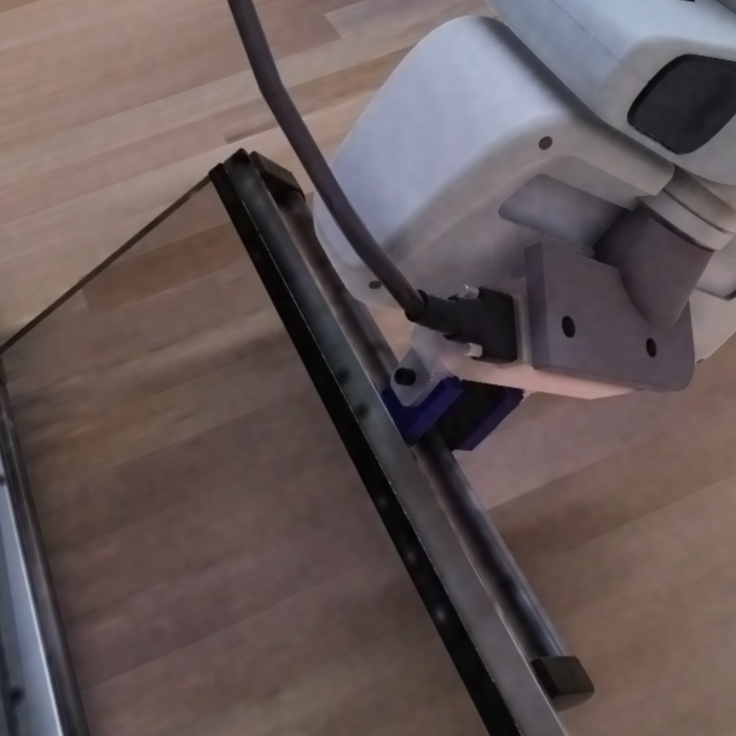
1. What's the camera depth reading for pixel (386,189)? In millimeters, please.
223 mm.
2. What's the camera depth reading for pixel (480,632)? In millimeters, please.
266 mm.
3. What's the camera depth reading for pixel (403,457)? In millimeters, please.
302 mm.
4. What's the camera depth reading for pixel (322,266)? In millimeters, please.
383 mm.
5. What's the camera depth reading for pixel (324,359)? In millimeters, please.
333 mm.
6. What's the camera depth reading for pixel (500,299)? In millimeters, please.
228 mm.
